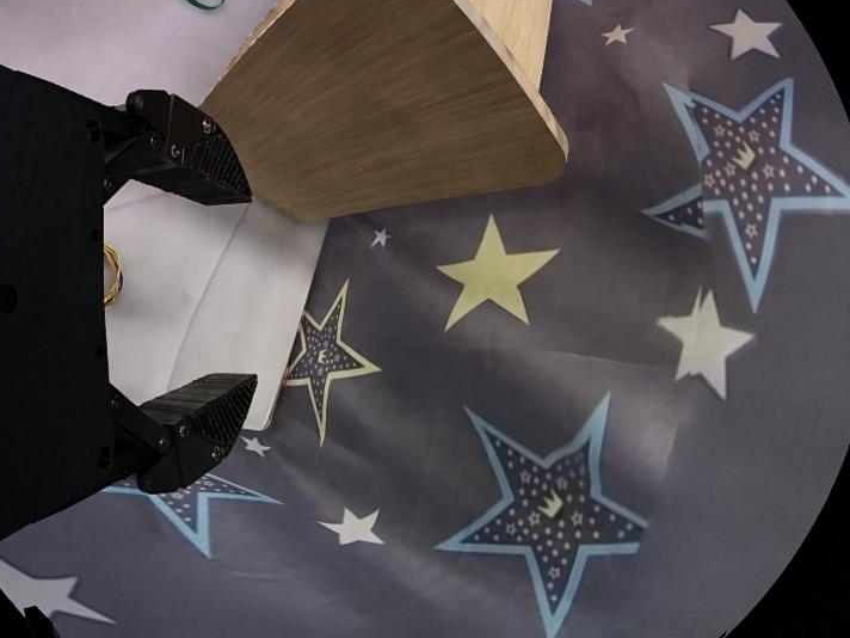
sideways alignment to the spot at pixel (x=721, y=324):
28.1 centimetres to the right
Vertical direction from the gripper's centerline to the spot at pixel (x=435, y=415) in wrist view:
down
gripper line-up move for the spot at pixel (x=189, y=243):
17.5 centimetres to the left / 5.0 centimetres up
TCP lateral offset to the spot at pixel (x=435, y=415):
10.2 centimetres to the right
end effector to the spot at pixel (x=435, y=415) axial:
14.8 centimetres
